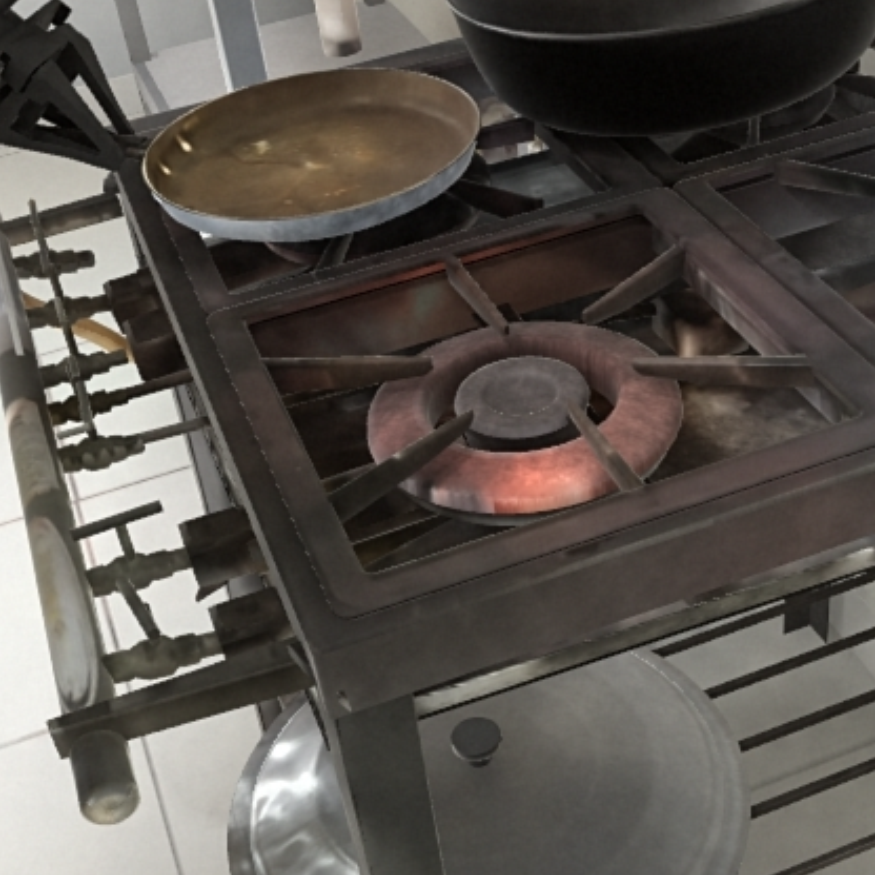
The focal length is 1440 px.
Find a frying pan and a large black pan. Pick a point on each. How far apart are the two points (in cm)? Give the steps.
Frying pan: at (205, 175), depth ≈ 97.5 cm
Large black pan: at (697, 85), depth ≈ 90.1 cm
Offset in the image plane ≈ 32.3 cm
Depth offset = 97.5 - 90.1 = 7.4 cm
Total distance = sqrt(offset in the image plane^2 + depth offset^2) = sqrt(32.3^2 + 7.4^2) = 33.1 cm
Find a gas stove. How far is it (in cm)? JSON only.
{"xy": [156, 299], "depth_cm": 102.0}
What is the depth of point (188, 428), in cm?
88.5
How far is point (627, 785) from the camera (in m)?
1.13
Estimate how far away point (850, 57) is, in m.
0.94
